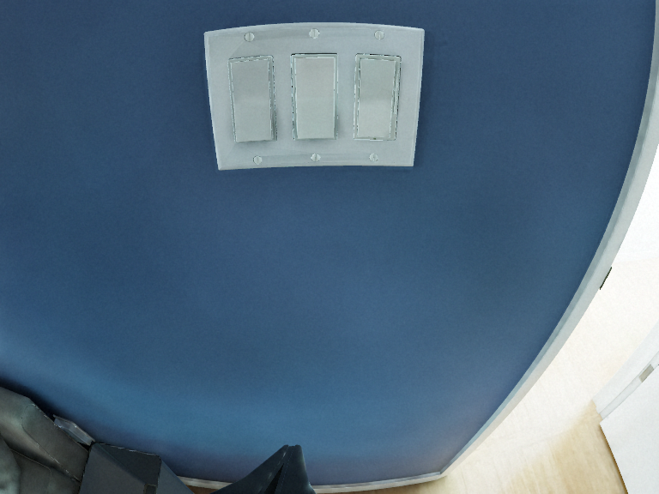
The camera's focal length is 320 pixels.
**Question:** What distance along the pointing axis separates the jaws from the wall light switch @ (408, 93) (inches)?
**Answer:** The wall light switch @ (408, 93): 7.1 in.

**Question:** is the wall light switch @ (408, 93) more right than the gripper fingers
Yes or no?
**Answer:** Yes

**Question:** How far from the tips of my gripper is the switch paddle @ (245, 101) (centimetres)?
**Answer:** Looks like 22.0 cm.

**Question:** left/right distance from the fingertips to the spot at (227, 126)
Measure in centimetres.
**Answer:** From here, 6.5 cm to the left.

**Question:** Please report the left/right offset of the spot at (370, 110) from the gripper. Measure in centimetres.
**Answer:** Looks like 4.3 cm to the right.

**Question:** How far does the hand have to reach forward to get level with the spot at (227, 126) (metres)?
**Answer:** 0.181 m.

